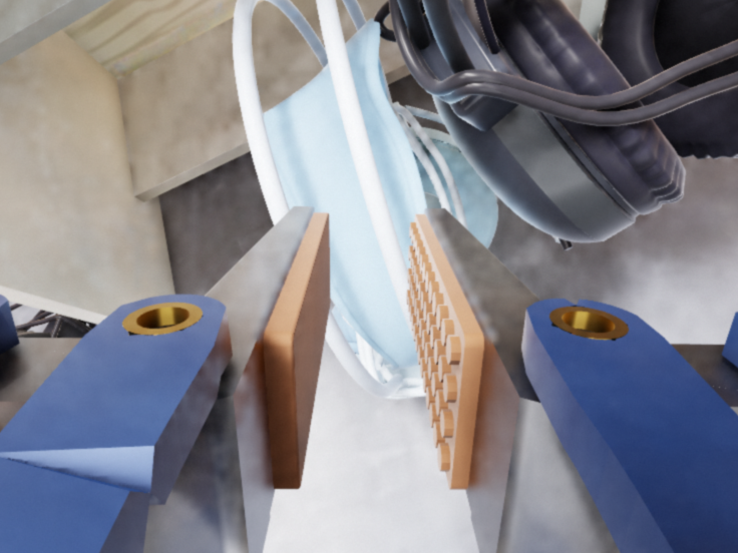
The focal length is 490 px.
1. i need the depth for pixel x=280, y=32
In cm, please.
41.4 centimetres
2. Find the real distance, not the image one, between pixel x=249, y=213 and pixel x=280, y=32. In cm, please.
15.5 centimetres
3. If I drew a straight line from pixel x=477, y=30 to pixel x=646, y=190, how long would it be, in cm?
7.2 centimetres
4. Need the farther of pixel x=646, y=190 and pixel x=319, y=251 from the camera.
pixel x=646, y=190
